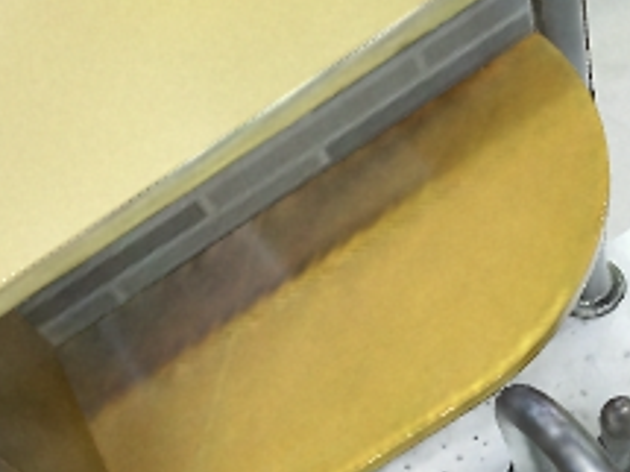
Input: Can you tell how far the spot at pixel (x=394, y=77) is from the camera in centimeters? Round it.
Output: 43 cm.
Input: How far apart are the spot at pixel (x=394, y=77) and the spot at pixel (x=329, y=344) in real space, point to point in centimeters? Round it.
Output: 12 cm.
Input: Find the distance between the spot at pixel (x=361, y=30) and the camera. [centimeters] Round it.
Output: 23 cm.
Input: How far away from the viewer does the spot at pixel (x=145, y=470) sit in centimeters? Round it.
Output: 38 cm.
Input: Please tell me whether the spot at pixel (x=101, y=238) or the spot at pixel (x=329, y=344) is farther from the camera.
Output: The spot at pixel (x=329, y=344).
